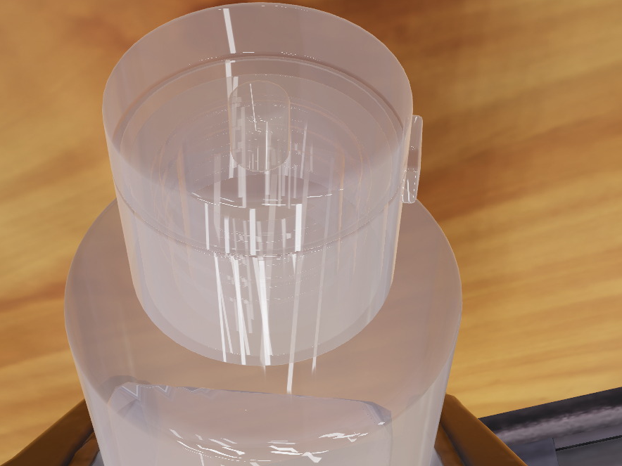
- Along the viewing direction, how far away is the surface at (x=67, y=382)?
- I'd say 19.3 cm.
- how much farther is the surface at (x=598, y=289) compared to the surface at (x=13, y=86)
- Just about 4.0 cm.
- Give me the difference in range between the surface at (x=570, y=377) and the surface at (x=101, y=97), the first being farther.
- The surface at (x=570, y=377) is farther by 5.9 cm.
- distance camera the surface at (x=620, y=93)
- Its depth is about 14.1 cm.
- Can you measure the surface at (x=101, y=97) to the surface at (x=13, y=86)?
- Straight line: 1.2 cm.
